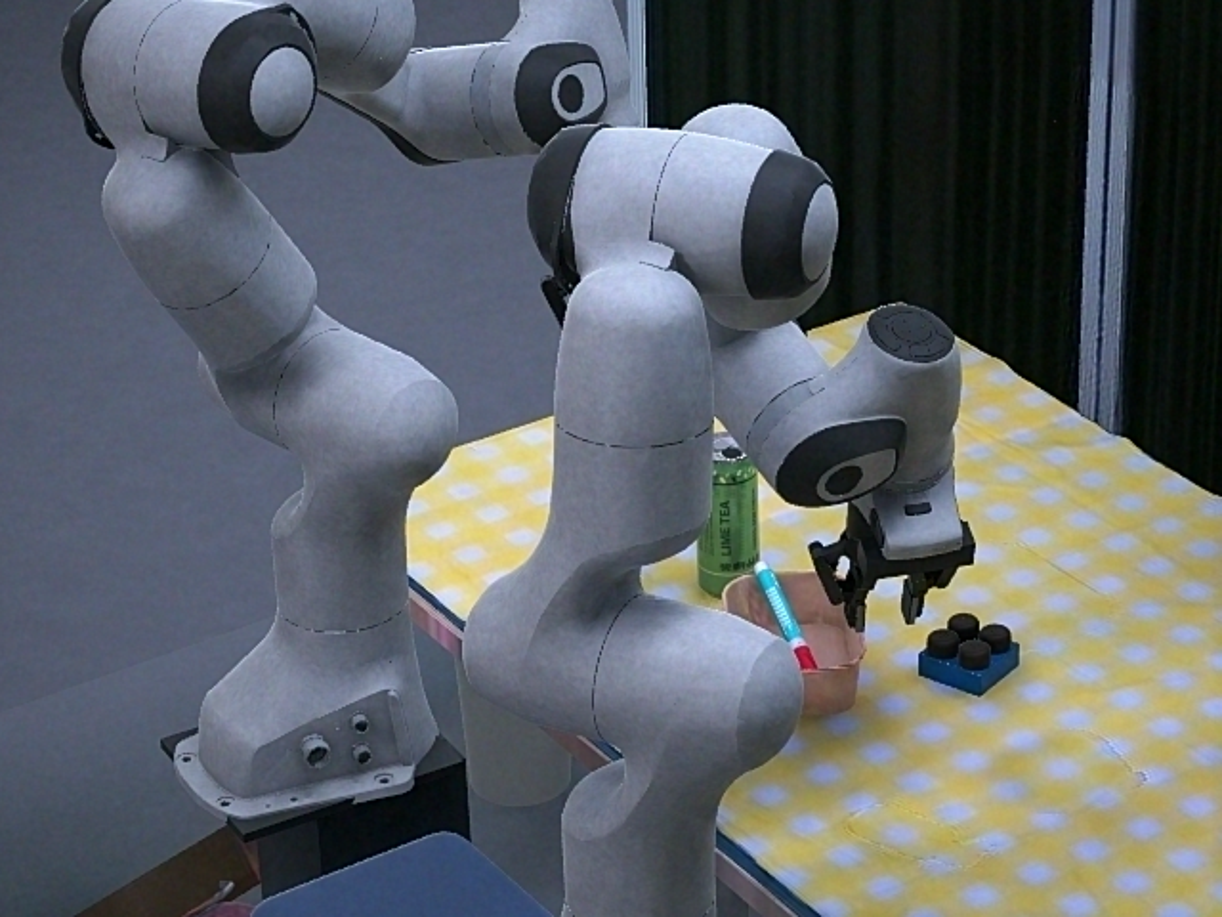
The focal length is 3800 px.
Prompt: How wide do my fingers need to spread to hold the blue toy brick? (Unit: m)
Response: roughly 0.08 metres

